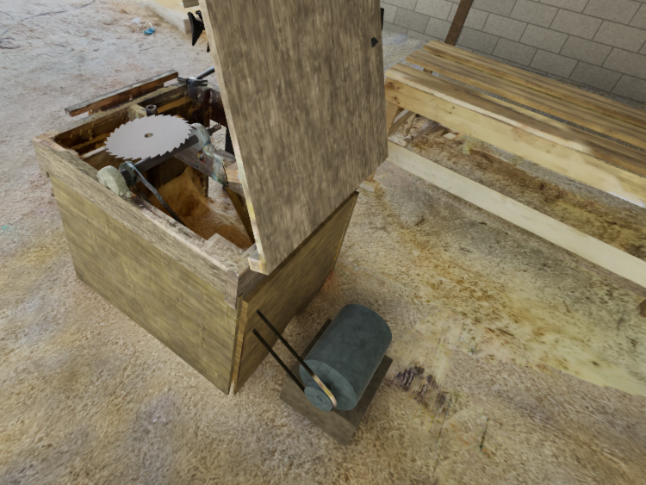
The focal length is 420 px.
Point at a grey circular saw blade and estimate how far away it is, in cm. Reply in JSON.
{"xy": [163, 136], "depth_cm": 146.5}
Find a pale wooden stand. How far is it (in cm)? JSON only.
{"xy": [515, 132], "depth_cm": 193.3}
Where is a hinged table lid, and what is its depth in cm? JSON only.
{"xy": [282, 95], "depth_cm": 101.6}
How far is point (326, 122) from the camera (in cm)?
119.6
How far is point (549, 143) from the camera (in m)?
1.87
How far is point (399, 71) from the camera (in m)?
2.20
